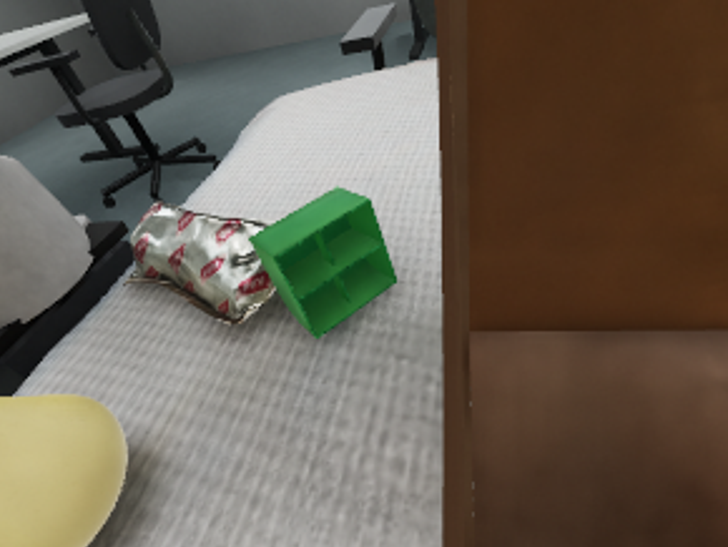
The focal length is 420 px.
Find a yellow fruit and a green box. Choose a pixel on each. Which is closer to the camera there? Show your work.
Yellow fruit: pixel (43, 480), depth: about 15.9 cm
Green box: pixel (345, 232), depth: about 27.7 cm
Comparison: 15.9 < 27.7
Closer: yellow fruit
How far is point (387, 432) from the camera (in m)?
0.201
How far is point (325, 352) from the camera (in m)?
0.245
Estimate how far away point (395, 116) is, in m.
0.468
